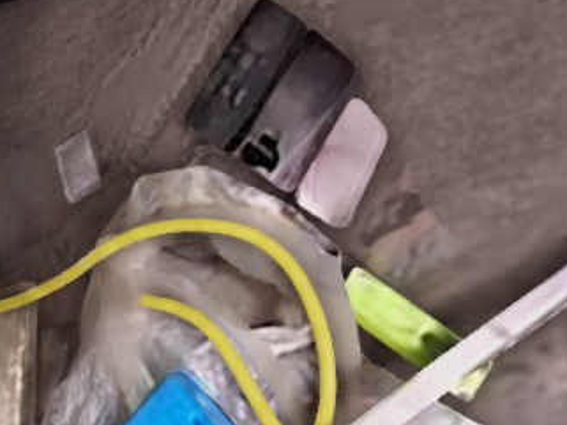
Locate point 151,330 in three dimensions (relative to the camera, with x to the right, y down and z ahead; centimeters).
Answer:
(-7.5, 6.7, 30.8)

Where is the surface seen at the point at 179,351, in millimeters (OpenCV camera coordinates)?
(-58, 78, 305)

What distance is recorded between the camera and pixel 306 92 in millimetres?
297

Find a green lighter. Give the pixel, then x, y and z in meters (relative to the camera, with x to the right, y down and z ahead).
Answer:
[375,300], at (0.041, 0.041, 0.270)

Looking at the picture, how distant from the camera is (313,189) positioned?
28.6 centimetres

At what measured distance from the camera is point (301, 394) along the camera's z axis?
283 millimetres

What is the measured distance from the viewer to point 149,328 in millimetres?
308

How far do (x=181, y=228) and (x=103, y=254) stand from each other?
1.96 inches

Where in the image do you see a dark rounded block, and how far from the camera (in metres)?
(248, 74), 0.311 metres

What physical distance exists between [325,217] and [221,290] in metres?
0.067

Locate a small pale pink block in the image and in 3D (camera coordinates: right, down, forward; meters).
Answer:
(334, 189), at (0.023, -0.011, 0.281)

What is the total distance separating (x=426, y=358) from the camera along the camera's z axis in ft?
0.843

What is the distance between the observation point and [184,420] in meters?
0.286

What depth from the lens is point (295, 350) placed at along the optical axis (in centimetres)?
28.6

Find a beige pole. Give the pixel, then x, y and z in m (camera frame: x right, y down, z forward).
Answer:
(6, 342), at (-0.181, 0.086, 0.342)

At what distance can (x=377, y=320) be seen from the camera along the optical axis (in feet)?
0.879
